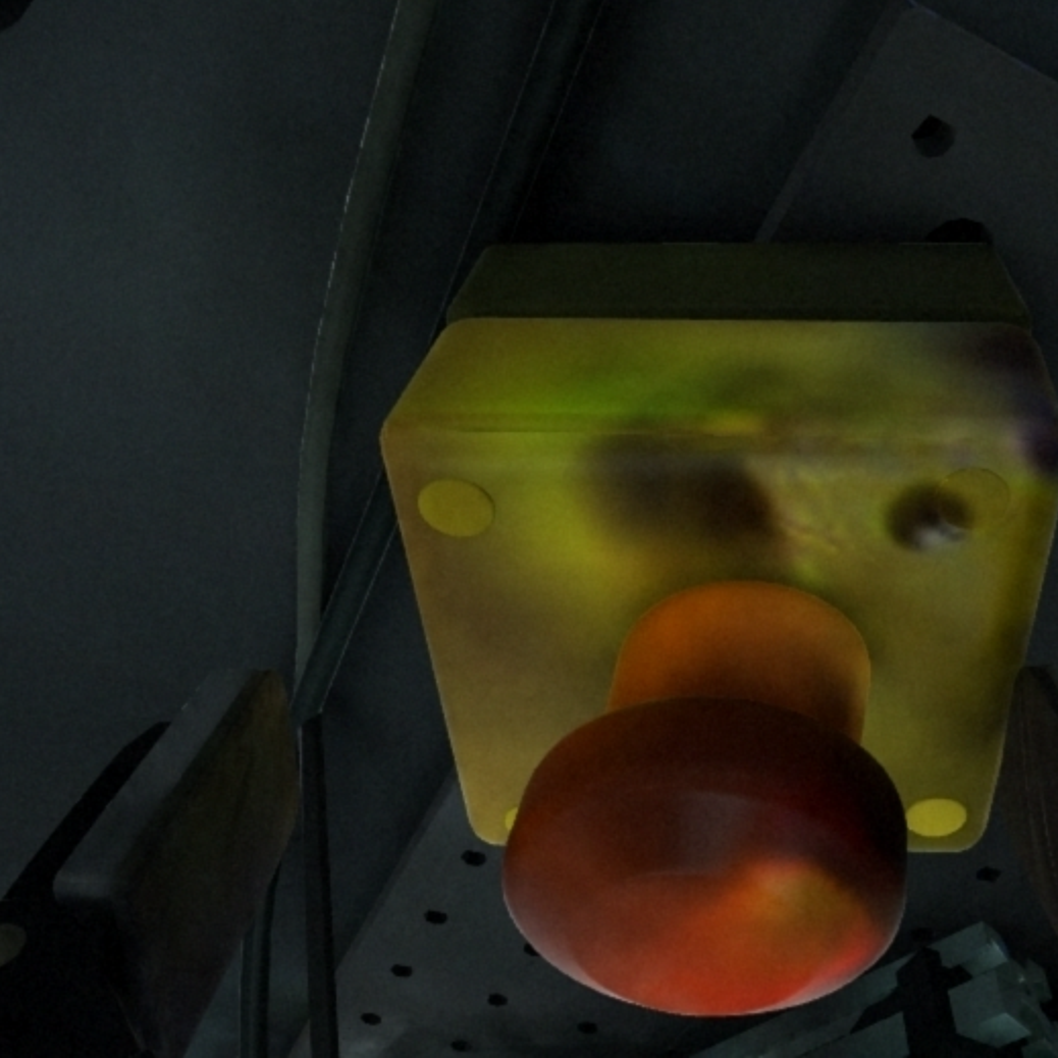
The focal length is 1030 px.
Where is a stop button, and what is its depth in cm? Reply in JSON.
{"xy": [688, 598], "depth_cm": 11.4}
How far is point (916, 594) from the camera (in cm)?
11.7
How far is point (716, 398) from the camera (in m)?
0.11
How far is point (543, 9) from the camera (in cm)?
14.3
